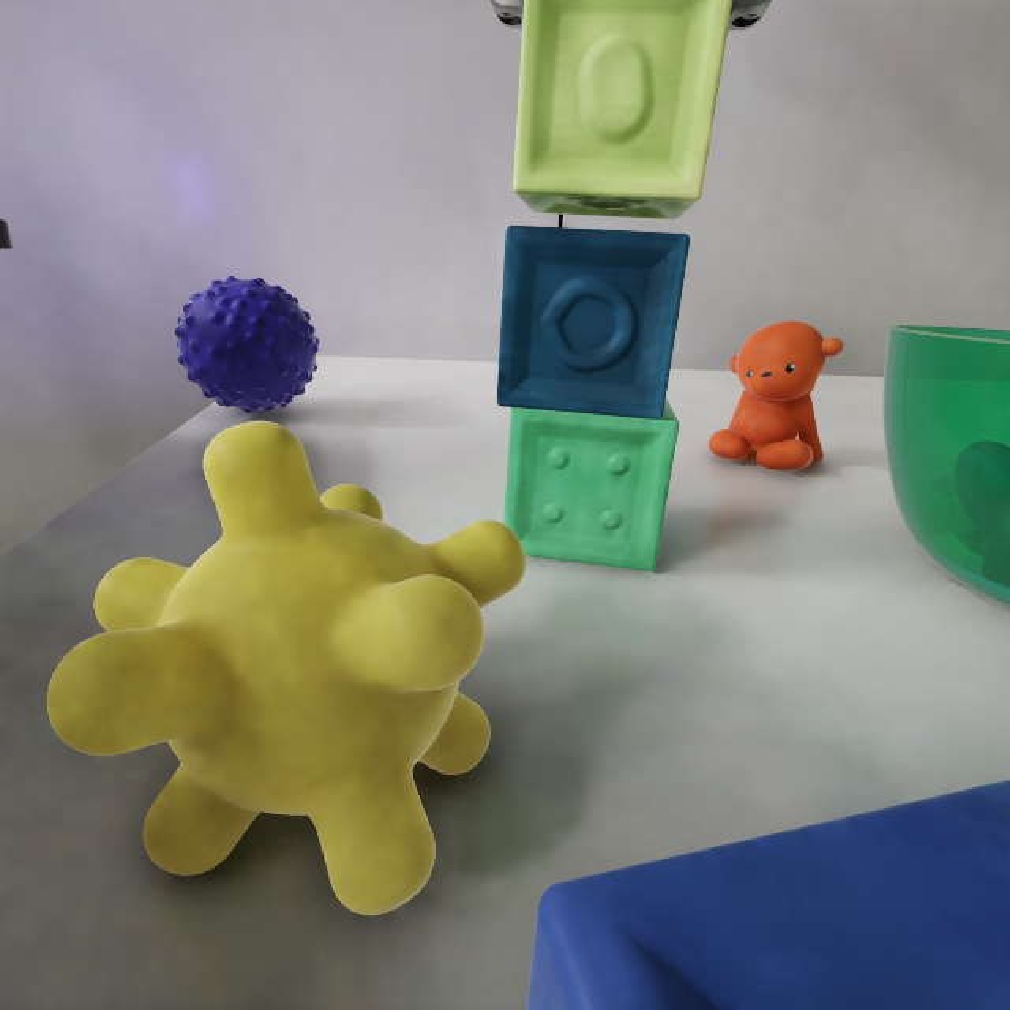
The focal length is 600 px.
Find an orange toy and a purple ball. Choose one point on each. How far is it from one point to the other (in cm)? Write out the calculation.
Orange toy: at (777, 355), depth ≈ 33.2 cm
Purple ball: at (232, 344), depth ≈ 35.0 cm
Difference in the image plane ≈ 31.2 cm
Depth difference = 35.0 - 33.2 = 1.8 cm
Distance = sqrt(difference in the image plane^2 + depth difference^2) = sqrt(31.2^2 + 1.8^2) = 31.3 cm
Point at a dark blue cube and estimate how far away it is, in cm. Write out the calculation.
Location: (583, 335)
Edge pixels: (587, 413), (597, 229)
Apparent span = sqrt((597 - 587)^2 + (413 - 229)^2) = 184 px
Real span ≈ 5.4 cm
Distance = focal length * real span / apparent span = 600 * 5.4 / 184 = 17.6 cm
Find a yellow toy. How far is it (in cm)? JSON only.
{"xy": [288, 712], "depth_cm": 7.8}
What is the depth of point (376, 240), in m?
0.652
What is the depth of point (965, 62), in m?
0.684
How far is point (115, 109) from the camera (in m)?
0.573
